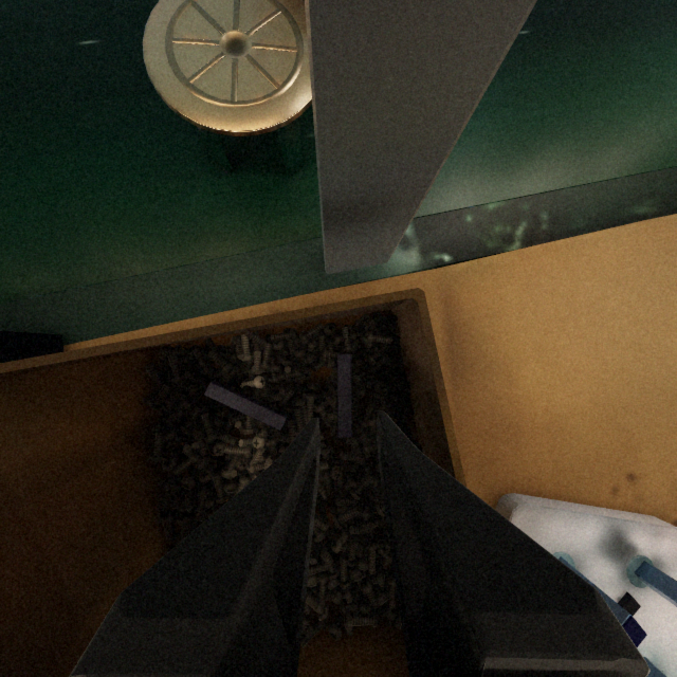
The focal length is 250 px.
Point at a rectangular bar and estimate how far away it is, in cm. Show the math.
Pixel: (342, 413)
Endpoints: (344, 353), (344, 437)
Apparent size = 437 - 353 = 84 px
Actual size ≈ 5.2 cm
Distance = focal length × actual size / apparent size = 250 × 5.2 / 84 = 15.5 cm
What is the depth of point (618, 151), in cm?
23.0
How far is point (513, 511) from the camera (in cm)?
18.0
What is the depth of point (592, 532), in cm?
18.2
